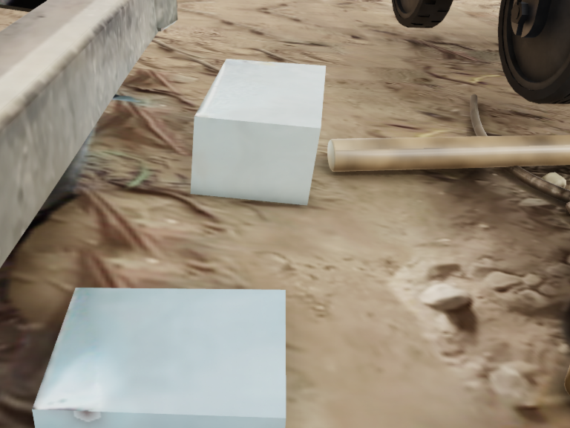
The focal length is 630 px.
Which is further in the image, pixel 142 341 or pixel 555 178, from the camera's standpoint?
pixel 555 178

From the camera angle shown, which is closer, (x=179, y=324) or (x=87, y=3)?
(x=179, y=324)

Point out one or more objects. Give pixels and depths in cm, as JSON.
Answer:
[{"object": "pale blue box", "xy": [238, 132], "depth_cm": 40.6}]

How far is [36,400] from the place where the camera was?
0.710ft

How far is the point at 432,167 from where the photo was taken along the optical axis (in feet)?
1.595

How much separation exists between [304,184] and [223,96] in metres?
0.089

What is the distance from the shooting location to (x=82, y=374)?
22.9cm

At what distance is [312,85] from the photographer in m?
0.486

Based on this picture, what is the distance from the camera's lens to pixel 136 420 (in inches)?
8.48

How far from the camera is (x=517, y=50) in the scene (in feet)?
2.102

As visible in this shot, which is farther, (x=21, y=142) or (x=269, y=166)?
(x=269, y=166)

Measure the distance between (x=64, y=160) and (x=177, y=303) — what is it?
0.246 feet

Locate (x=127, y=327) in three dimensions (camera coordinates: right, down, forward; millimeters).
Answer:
(-63, 45, 254)

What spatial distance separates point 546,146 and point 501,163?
38mm

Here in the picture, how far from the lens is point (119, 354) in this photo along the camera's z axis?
23.9 centimetres

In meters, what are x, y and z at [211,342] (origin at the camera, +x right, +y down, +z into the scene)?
(-0.029, 0.050, 0.249)

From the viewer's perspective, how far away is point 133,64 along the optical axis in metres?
0.370

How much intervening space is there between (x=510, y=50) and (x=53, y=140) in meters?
0.537
